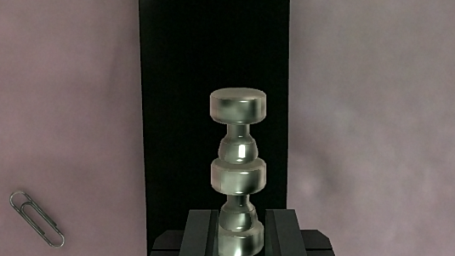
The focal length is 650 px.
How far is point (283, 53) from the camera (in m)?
0.204
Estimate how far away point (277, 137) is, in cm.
20.9
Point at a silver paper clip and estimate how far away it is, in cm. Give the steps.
Pixel: (33, 223)
Endpoints: (12, 192), (62, 245)
Size in the image = sqrt((62 - 12)^2 + (245 - 192)^2) = 73 px
True size: about 2.8 cm
Depth = focal length * true size / size in the image = 650 * 2.8 / 73 = 24.9 cm
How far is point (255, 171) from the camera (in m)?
0.147
